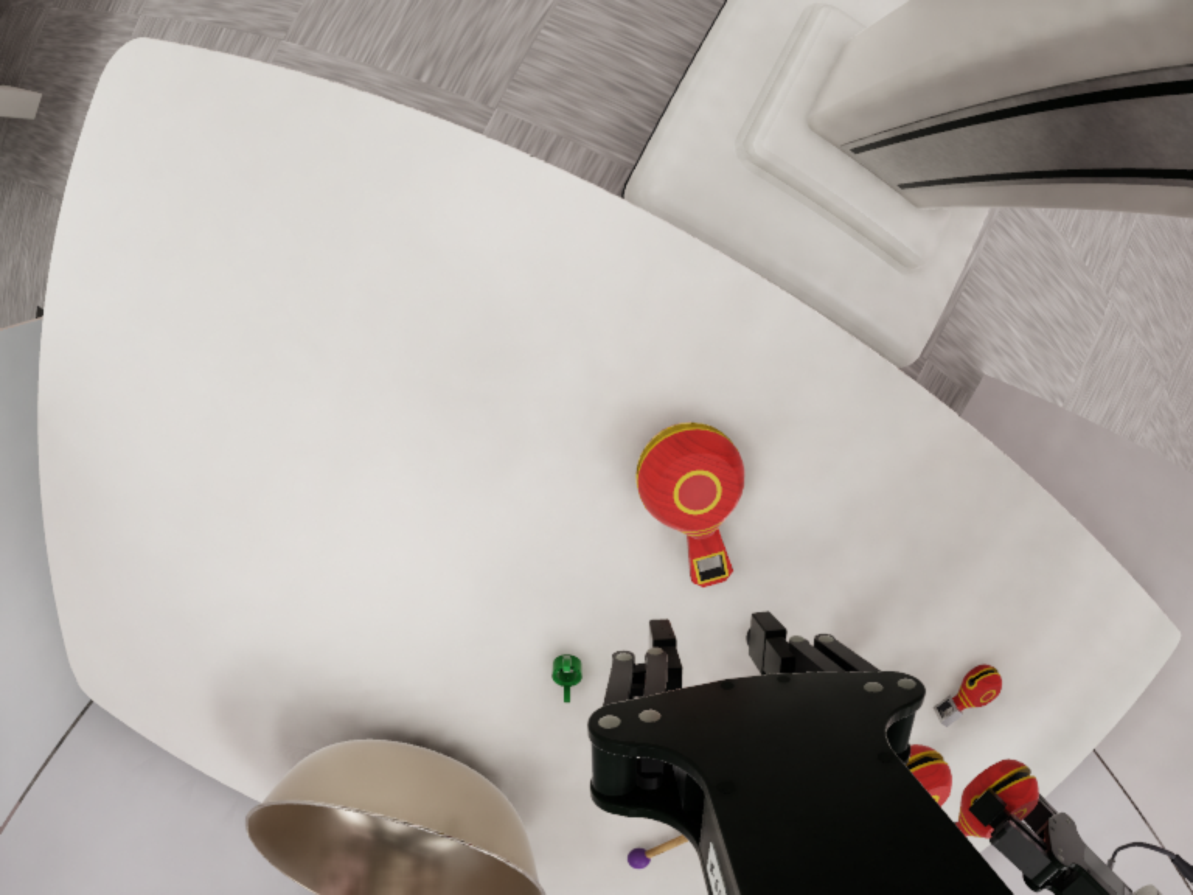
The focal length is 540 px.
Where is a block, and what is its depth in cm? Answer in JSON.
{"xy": [692, 497], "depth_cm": 23.2}
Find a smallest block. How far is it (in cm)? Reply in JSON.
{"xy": [971, 687], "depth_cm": 32.2}
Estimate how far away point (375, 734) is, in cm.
33.5
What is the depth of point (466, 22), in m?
0.751
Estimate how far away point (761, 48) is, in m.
0.533
